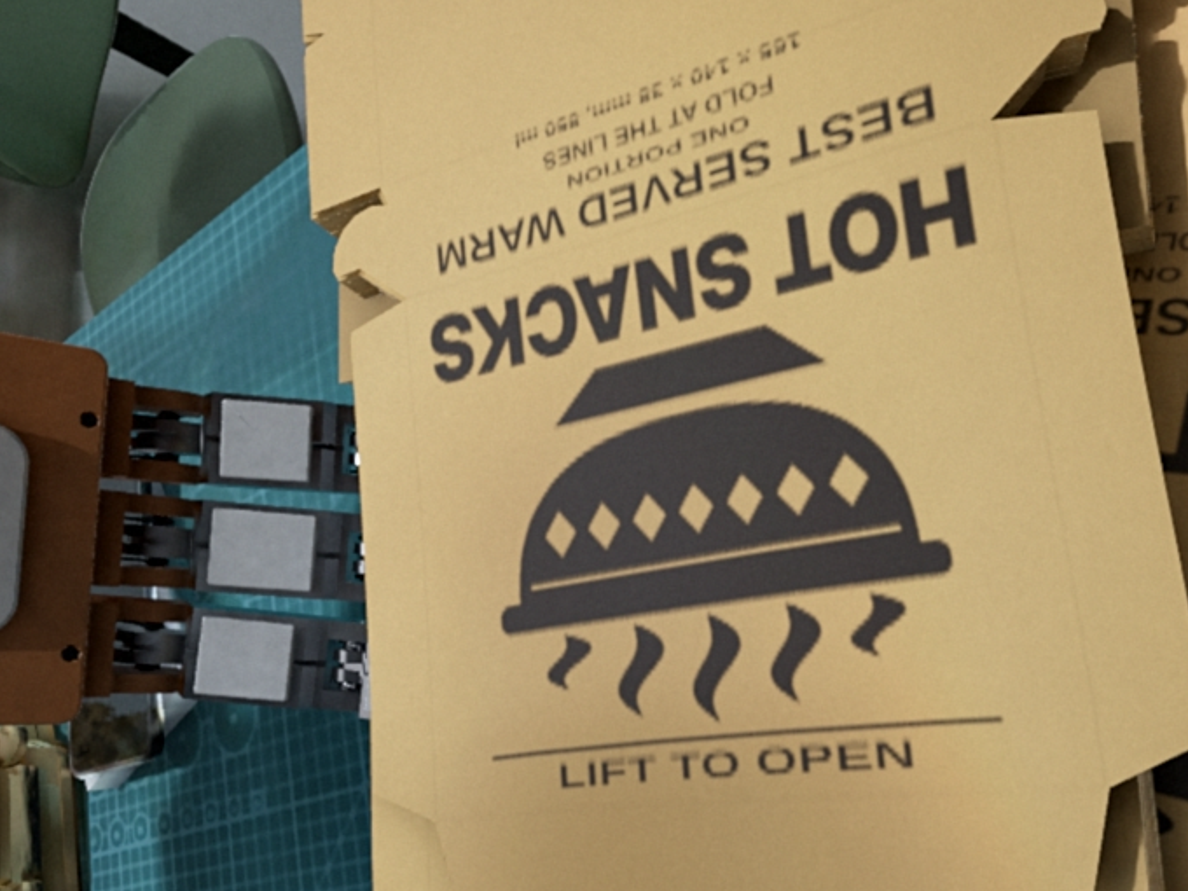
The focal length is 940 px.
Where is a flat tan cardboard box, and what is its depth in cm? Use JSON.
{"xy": [860, 372], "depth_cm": 21.9}
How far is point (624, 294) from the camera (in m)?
0.245
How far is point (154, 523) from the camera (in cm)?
32.6
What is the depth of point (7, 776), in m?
0.495
